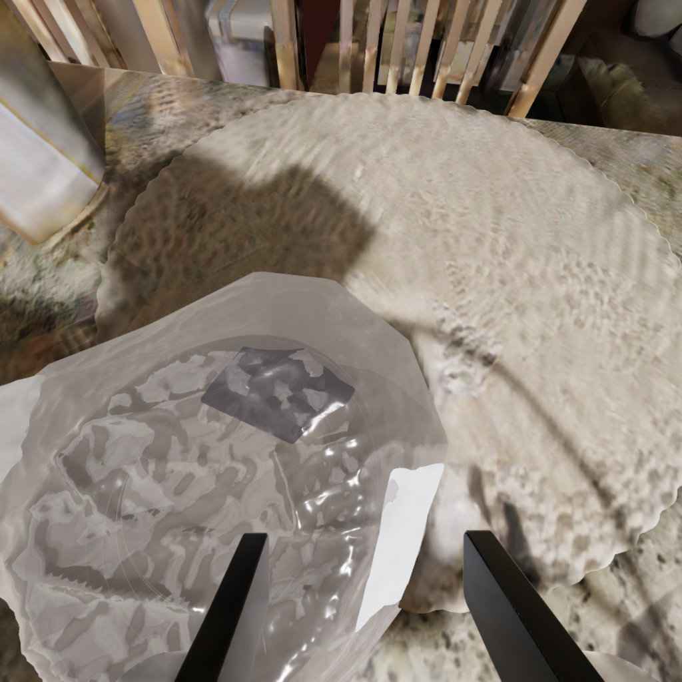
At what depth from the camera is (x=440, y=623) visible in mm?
98

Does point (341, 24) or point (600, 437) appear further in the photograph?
point (341, 24)

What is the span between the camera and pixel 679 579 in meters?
0.10

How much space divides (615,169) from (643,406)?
0.705ft

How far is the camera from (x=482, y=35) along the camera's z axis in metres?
0.41

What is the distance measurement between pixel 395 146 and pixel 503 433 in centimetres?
23.1

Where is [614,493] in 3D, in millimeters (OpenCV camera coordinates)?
(123, 68, 112)

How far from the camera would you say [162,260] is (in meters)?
0.16

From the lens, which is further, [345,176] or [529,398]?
[345,176]

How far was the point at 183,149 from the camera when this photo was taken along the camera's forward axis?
21.2 cm

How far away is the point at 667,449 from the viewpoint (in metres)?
0.12

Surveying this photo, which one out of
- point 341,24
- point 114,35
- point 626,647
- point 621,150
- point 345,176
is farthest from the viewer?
point 114,35

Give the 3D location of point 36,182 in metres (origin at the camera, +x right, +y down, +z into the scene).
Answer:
(-0.192, -0.100, 0.157)

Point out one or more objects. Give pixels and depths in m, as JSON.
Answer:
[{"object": "wooden chair", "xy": [555, 24], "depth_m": 0.367}]

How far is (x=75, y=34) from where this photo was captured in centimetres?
34.1

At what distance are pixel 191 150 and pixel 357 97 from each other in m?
0.16

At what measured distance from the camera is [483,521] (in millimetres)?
107
